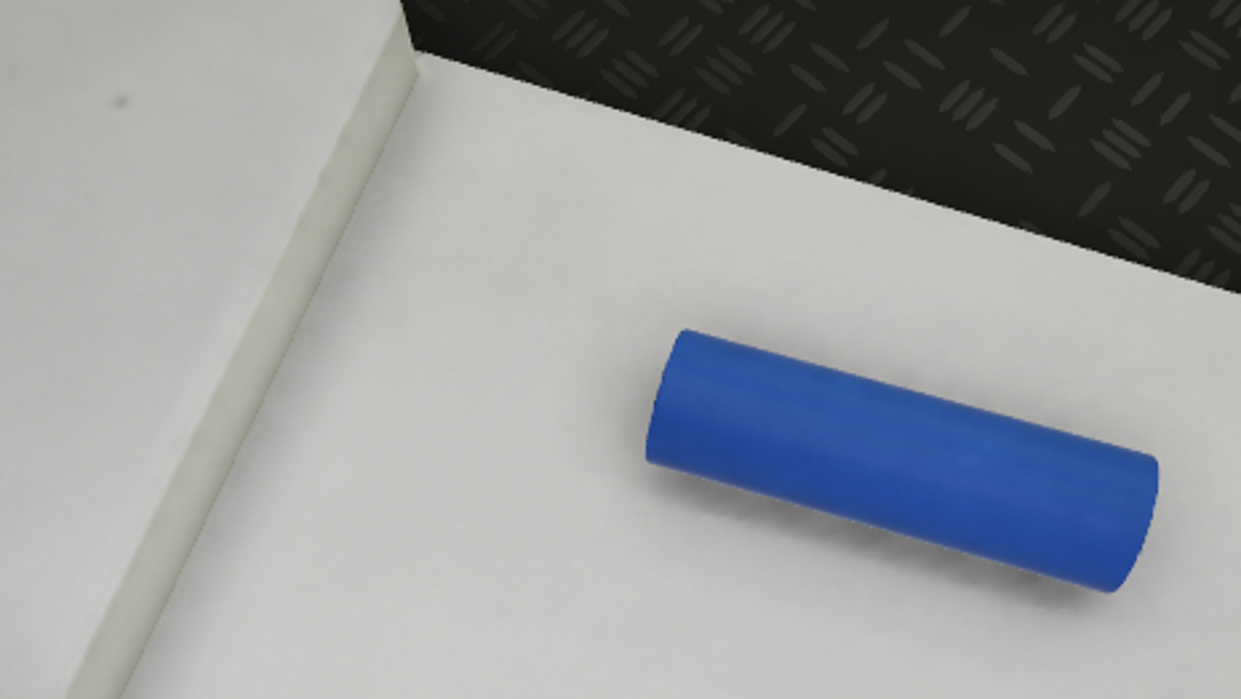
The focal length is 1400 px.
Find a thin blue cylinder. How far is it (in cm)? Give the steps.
Pixel: (785, 446)
Edge pixels: (656, 395), (1147, 529)
Apparent size = √((1147 - 656)² + (529 - 395)²) = 509 px
Physical size ≈ 4.9 cm
Depth = focal length · physical size / apparent size = 1400 · 4.9 / 509 = 13.5 cm
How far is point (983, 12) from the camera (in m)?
0.18
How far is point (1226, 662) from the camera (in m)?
0.14
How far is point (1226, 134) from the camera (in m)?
0.17
